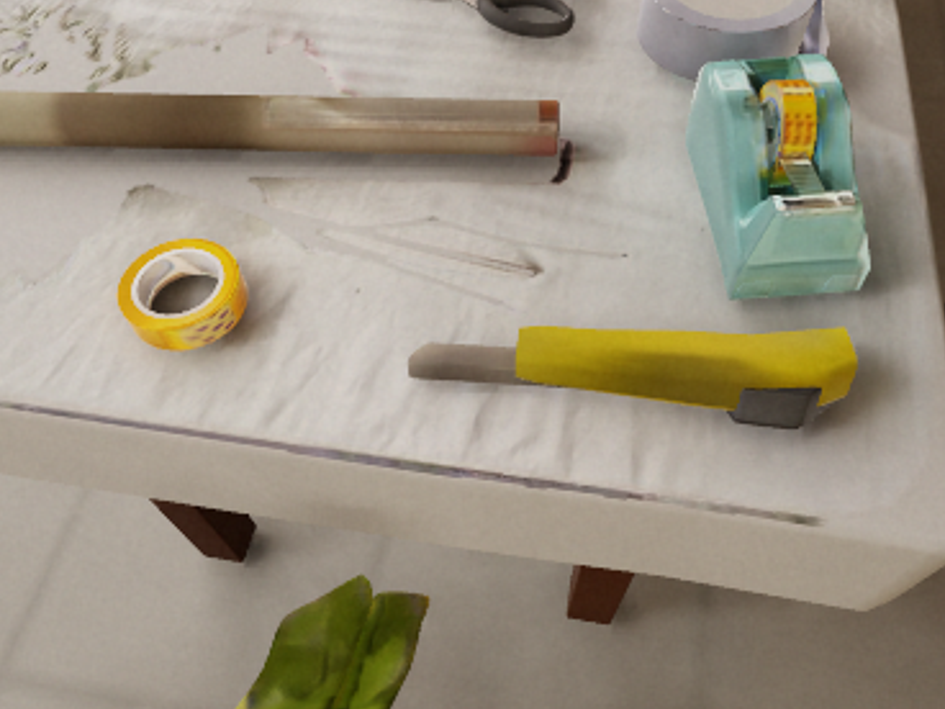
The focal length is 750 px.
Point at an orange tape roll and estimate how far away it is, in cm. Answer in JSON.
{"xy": [209, 327], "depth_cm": 29.4}
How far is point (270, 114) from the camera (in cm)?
33.5
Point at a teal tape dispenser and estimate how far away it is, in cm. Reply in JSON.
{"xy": [748, 170], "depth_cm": 29.8}
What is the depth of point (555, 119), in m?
0.330
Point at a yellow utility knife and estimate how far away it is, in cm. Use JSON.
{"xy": [792, 378], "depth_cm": 26.0}
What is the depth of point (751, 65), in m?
0.321
